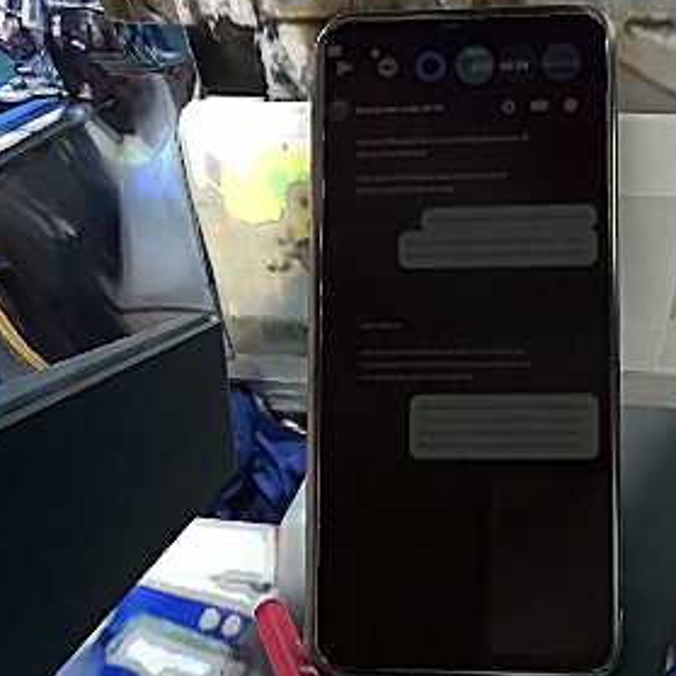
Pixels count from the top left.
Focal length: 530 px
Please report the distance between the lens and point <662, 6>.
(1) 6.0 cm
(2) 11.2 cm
(2) 11.2 cm
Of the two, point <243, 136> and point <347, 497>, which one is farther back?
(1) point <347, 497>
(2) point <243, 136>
(2) point <243, 136>
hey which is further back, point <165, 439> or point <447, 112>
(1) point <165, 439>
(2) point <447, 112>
(2) point <447, 112>
